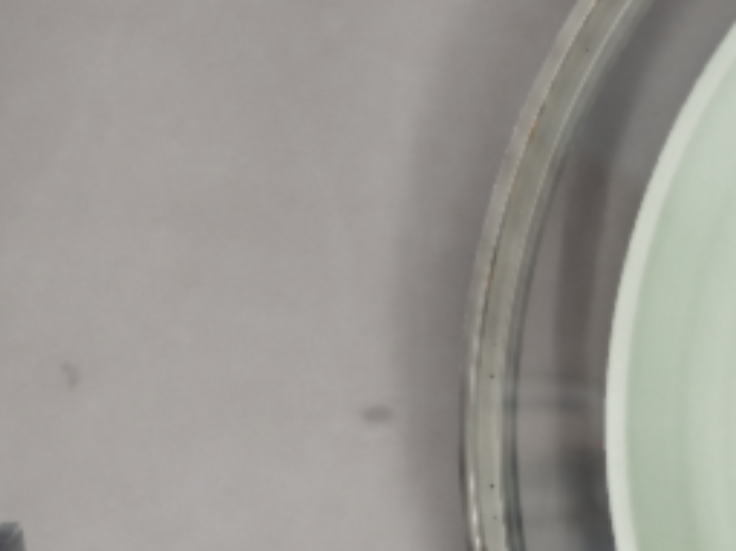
Operator: How far away from the viewer does the spot at pixel (492,232) sit?
(A) 11 centimetres (B) 24 centimetres (C) 35 centimetres (D) 16 centimetres
Robot: (B)
Operator: Depth of the spot at pixel (272,465) from the viewer?
(A) 27 centimetres (B) 6 centimetres (C) 13 centimetres
Robot: (A)
Operator: What depth would a depth sensor at the camera report for the spot at pixel (249,488)?
(A) 232 centimetres (B) 55 centimetres (C) 27 centimetres (D) 113 centimetres
Robot: (C)
Operator: In this picture, how far from the camera is the spot at pixel (480,30)?
(A) 27 centimetres (B) 6 centimetres (C) 13 centimetres (D) 3 centimetres
Robot: (A)
Operator: Find out if the spot at pixel (145,437) is farther than 60 centimetres from the camera
(A) No (B) Yes
Robot: (A)
Operator: Is the gap between the camera and the spot at pixel (255,33) smaller than 60 centimetres?
(A) No (B) Yes
Robot: (B)
Operator: distance from the spot at pixel (145,437) to the spot at pixel (272,465)?
(A) 2 centimetres (B) 1 centimetre
Robot: (A)
